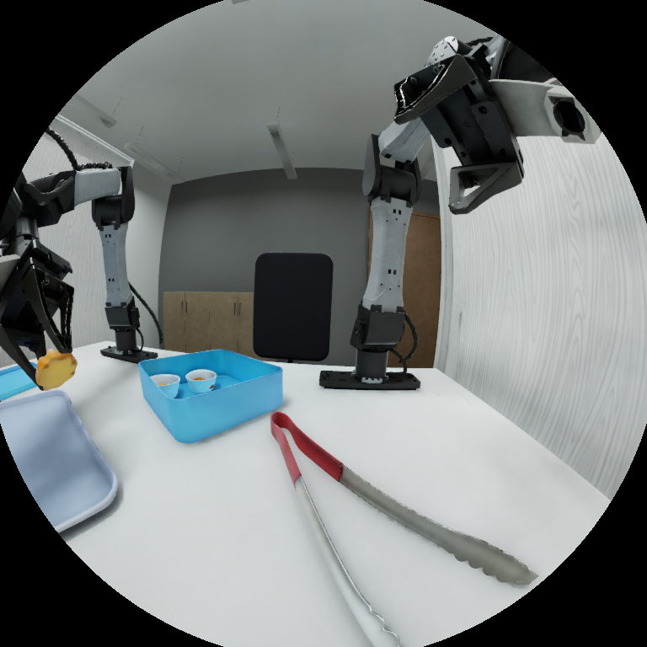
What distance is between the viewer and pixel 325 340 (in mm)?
1342

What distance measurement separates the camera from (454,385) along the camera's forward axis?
436mm

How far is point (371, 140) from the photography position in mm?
317

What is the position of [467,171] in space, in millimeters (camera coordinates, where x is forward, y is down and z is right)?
(133, -121, 115)

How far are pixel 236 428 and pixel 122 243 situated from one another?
0.471 meters

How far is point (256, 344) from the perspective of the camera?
135.6cm

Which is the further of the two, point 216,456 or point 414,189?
point 414,189

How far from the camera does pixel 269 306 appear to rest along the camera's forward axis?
52.36 inches

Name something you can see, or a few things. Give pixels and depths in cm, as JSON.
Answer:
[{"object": "blue box", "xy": [243, 378], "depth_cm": 40.9}, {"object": "yellow cookie", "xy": [66, 366], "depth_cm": 10.3}, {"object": "paper cup", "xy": [198, 387], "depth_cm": 34.0}]

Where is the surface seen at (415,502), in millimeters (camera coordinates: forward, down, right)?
(149, 155, 80)

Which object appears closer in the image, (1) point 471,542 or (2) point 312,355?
(1) point 471,542

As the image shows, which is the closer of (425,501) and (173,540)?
(173,540)

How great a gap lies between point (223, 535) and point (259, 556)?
31mm

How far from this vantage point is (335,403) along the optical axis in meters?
0.359

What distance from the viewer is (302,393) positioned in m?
0.397

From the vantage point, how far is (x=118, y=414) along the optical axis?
0.725ft

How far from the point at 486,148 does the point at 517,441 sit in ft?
1.099

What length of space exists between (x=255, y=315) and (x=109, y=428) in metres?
1.175
